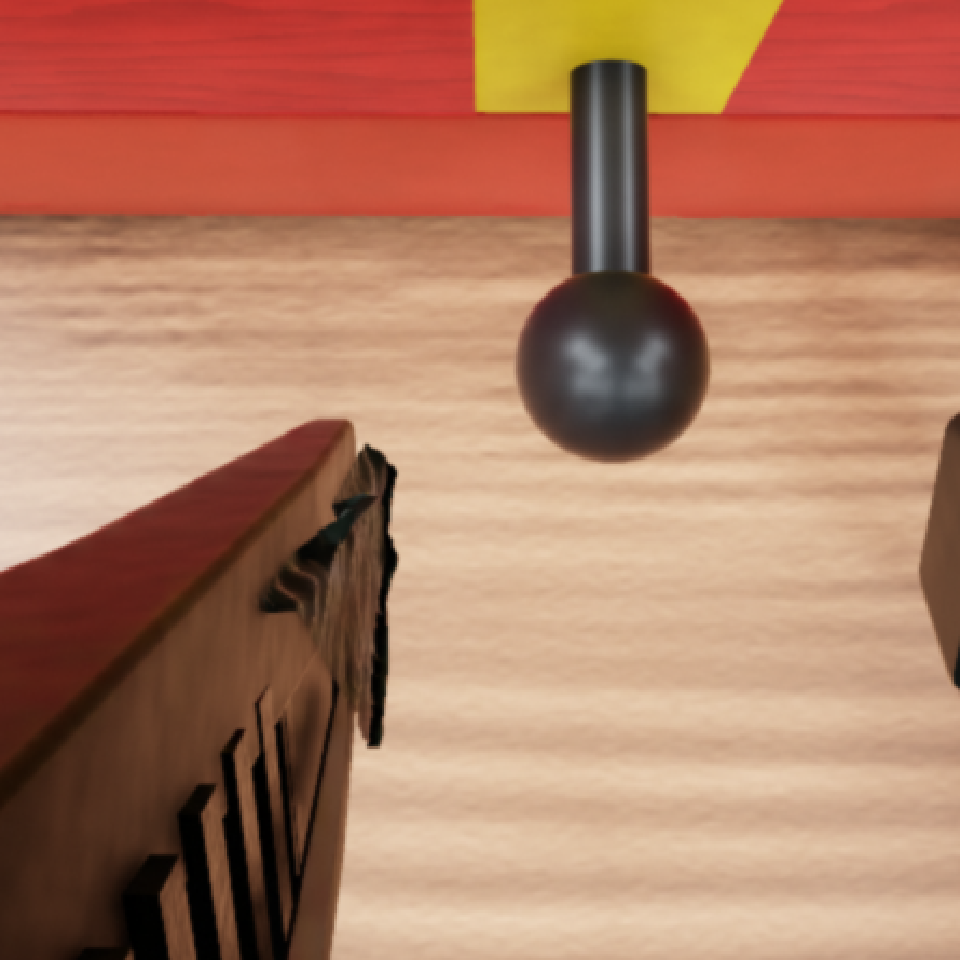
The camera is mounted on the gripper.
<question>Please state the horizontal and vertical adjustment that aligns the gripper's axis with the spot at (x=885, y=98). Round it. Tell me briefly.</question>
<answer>Just 3 cm to the right and 1 cm up.</answer>
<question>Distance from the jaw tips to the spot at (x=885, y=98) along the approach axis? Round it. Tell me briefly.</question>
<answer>About 5 cm.</answer>
